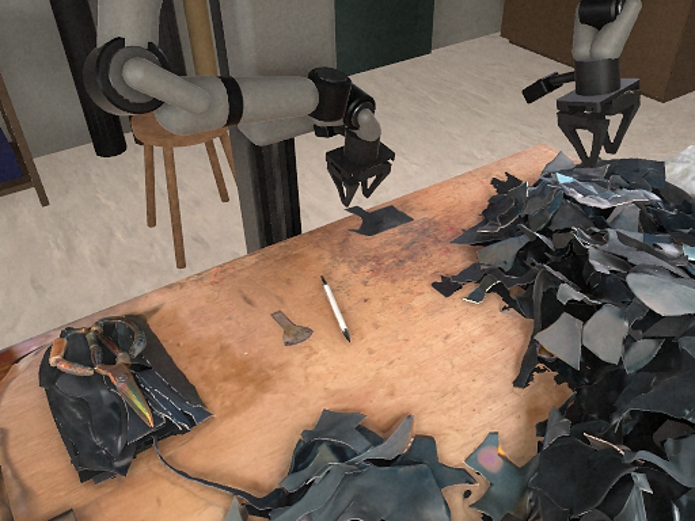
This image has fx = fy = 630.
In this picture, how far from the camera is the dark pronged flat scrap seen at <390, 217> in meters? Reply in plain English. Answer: 1.103 m, roughly.
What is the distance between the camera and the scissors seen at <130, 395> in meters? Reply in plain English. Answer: Somewhere near 0.746 m.
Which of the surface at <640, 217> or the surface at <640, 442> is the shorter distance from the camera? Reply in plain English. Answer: I'd say the surface at <640, 442>.
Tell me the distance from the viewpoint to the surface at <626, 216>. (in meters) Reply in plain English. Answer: About 0.988 m.
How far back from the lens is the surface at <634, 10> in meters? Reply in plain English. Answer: Looks like 0.781 m.
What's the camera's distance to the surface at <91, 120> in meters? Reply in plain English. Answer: Estimated at 2.664 m.
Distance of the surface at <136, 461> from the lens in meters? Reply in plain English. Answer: About 0.728 m from the camera.
